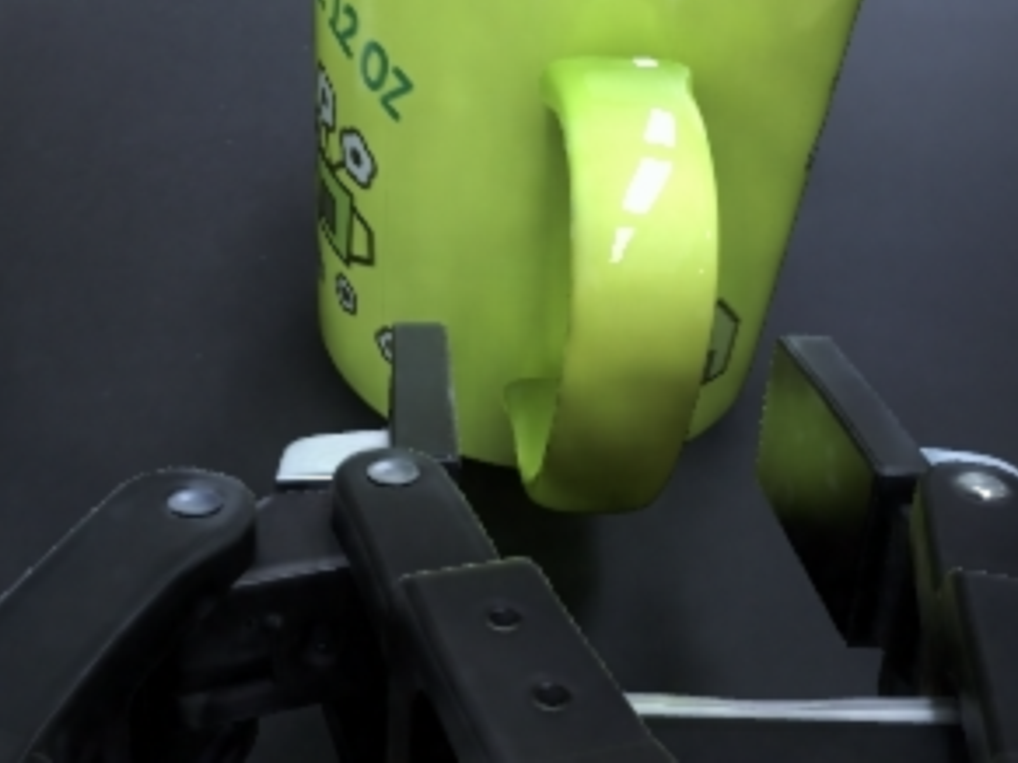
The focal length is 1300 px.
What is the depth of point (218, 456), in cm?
22.2
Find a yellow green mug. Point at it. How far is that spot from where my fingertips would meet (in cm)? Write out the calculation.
Where the fingertips would meet: pixel (599, 392), depth ≈ 17.2 cm
Yellow green mug: pixel (498, 176), depth ≈ 18.5 cm
Forward = object depth - fingertip depth = 18.5 - 17.2 = 1.3 cm
Right of the fingertips ≈ -1.2 cm
Down from the fingertips ≈ -2.9 cm
Total distance = √(forward² + right² + down²) = √(1.3² + (-1.2)² + (-2.9)²) = 3.4 cm
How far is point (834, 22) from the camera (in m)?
0.181
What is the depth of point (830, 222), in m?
0.283
